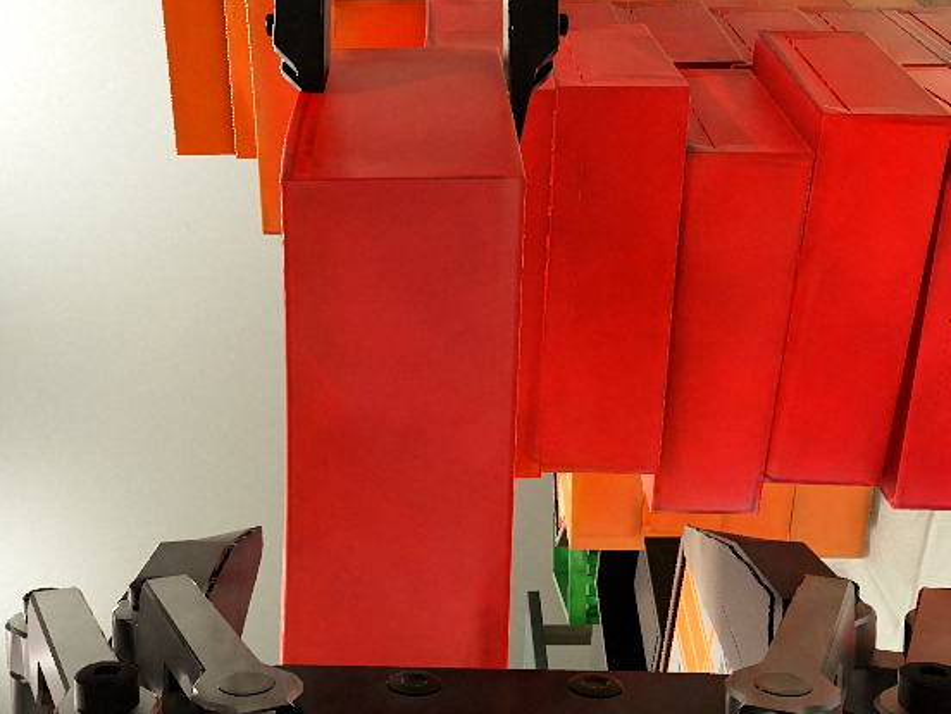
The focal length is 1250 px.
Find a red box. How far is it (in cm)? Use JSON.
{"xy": [435, 190], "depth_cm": 23.6}
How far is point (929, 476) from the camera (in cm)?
48.1
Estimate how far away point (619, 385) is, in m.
0.466
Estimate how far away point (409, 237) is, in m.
0.241
